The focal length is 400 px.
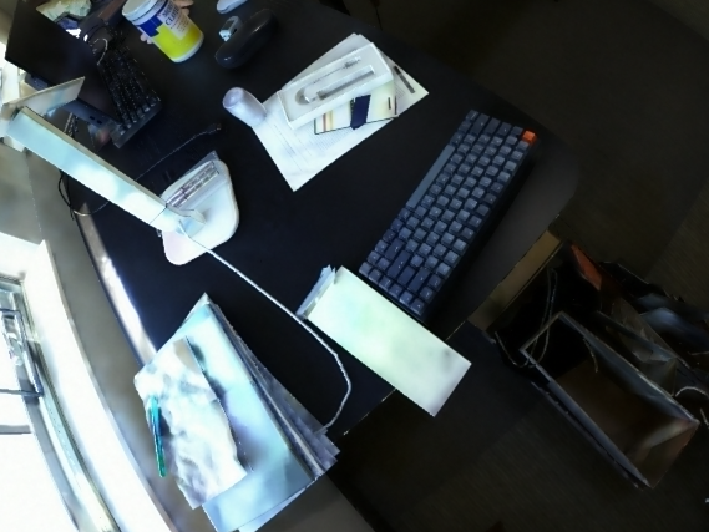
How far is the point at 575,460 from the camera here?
1.02m

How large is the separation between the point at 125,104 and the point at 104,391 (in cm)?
69.6

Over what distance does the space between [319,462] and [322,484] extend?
0.68 metres

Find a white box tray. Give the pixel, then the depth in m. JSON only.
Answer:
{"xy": [329, 82], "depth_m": 0.658}

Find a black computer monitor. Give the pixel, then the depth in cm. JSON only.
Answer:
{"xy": [47, 44], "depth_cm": 64.4}

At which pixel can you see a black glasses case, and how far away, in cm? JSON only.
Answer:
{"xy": [259, 35], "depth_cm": 74.2}

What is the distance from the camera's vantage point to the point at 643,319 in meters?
0.87

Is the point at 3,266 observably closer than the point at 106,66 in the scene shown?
Yes

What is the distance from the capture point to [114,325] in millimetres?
872

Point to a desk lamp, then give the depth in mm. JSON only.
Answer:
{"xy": [203, 227], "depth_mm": 681}

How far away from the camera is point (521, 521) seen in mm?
1021

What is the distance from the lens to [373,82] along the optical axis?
25.01 inches

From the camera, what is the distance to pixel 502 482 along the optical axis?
1.07 meters

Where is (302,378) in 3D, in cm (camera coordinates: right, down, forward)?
(-7.7, 16.8, 57.6)

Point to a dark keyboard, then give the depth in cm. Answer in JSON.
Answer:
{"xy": [500, 163], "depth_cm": 51.2}

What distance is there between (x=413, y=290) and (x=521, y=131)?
0.901 ft

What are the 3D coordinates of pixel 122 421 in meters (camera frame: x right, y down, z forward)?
(-0.460, 0.321, 0.666)

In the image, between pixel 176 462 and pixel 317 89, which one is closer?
pixel 176 462

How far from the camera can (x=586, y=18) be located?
1.32m

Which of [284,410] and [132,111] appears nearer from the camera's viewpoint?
[284,410]

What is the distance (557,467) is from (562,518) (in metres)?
0.19

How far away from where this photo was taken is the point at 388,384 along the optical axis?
538mm
